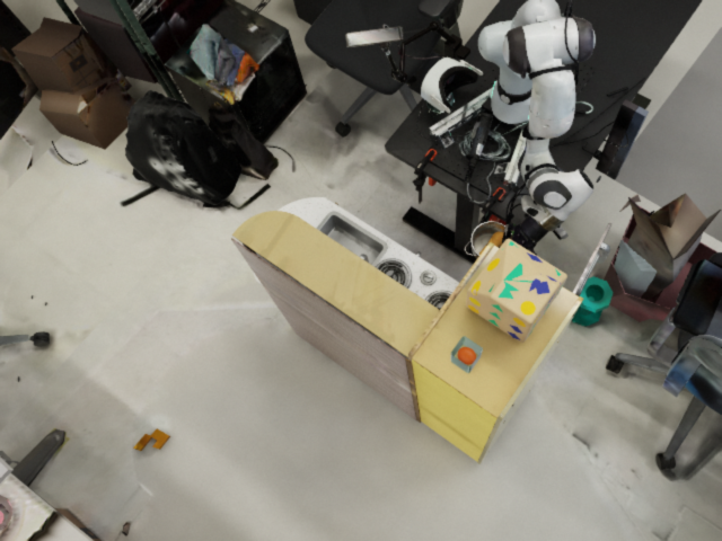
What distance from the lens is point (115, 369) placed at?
9.697 ft

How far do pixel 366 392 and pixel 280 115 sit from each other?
4.466ft

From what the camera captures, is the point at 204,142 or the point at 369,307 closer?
the point at 369,307

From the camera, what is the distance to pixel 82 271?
123.58 inches

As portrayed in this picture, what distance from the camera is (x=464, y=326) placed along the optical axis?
5.995ft

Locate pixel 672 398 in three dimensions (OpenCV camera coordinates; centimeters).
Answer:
(118.3, 48.6, 268.0)

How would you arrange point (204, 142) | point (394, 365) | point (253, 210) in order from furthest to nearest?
point (253, 210)
point (204, 142)
point (394, 365)

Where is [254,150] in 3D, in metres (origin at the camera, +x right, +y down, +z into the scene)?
(-0.463, -0.522, 3.069)

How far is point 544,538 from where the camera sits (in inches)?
100.41

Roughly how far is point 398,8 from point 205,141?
3.160 ft

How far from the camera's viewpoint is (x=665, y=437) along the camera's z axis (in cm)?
263.1

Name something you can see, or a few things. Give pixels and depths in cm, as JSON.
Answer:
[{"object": "dark bag", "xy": [238, 140], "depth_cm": 299.0}, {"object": "backpack", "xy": [179, 149], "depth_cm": 290.0}, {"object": "packing carton", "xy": [676, 239], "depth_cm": 232.3}, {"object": "silver pot", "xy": [483, 233], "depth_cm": 222.8}, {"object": "white vr headset", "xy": [451, 69], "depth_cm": 229.4}]

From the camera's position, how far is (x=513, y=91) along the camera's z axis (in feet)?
7.140

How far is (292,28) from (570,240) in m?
1.714

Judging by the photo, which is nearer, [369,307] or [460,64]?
[369,307]

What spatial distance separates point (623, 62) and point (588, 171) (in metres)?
0.708

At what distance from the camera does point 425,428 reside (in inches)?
107.65

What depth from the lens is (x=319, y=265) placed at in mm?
1953
